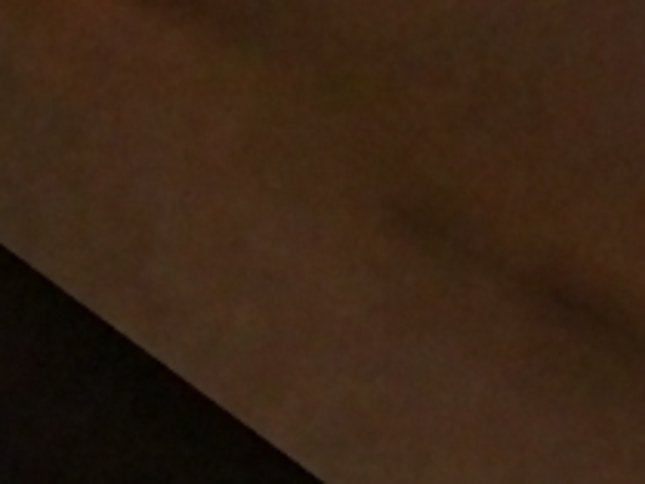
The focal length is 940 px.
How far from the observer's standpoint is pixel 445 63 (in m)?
0.162

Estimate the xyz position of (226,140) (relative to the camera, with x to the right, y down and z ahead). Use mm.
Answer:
(-20, -20, 188)

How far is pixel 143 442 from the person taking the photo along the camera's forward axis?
471mm

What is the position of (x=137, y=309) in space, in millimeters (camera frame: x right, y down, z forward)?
(-43, 15, 213)

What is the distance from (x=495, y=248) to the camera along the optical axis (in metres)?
0.166

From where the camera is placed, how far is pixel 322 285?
0.608 feet

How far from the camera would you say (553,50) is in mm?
154

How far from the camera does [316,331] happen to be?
18.9 cm

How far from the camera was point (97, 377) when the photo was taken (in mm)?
501

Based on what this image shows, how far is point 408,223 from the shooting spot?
17.3cm

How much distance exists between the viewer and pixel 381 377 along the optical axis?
0.184 meters
